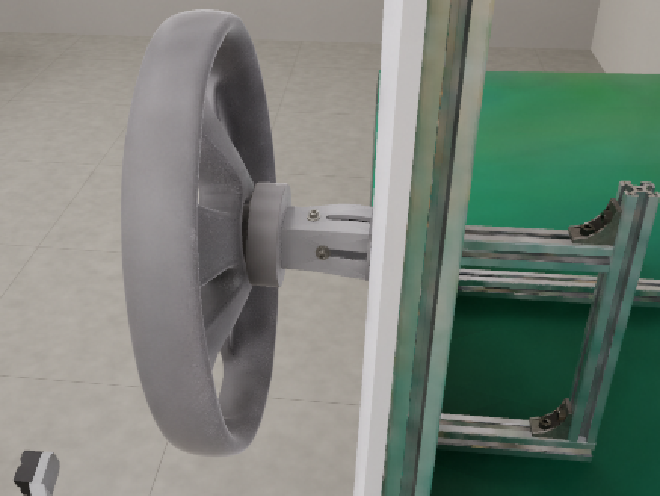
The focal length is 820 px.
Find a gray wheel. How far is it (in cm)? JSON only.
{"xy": [209, 142], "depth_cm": 51.3}
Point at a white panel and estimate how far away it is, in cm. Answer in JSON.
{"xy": [391, 183], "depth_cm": 19.2}
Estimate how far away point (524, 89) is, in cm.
129.2
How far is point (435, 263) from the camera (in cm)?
29.9
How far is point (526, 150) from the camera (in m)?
1.092
